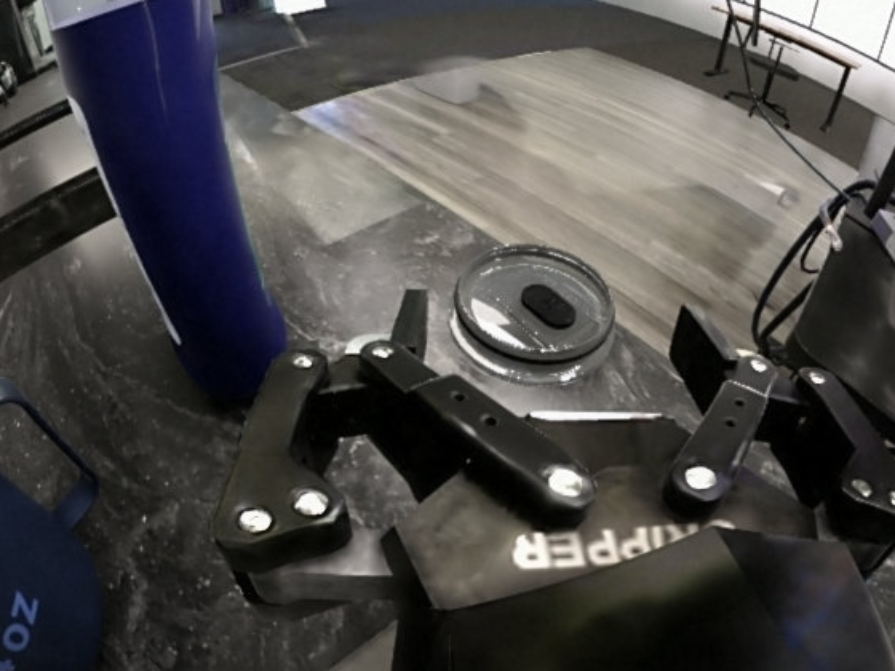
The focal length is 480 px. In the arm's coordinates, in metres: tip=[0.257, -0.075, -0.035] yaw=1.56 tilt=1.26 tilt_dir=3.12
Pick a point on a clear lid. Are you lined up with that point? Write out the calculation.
Clear lid: pixel (560, 320)
Spot straight below the gripper: (527, 403)
Error right in the picture ≈ 0.016 m
Error up in the picture ≈ 0.035 m
Picture right, in the arm's axes = (cos(yaw), sin(yaw)) = (cos(1.56), sin(1.56)) = (0.011, 1.000)
Picture up, in the arm's axes = (-sin(yaw), cos(yaw)) = (-1.000, 0.011)
Move = error right × picture right + error up × picture up = 0.016 × (0.011, 1.000) + 0.035 × (-1.000, 0.011) = (-0.035, 0.016) m
Target = tip + move = (0.257, -0.075) + (-0.035, 0.016) = (0.222, -0.059) m
Length of the move = √((-0.035)² + 0.016²) = 0.038 m
Lined up (within 0.02 m)? 0.038 ≥ 0.02, so no
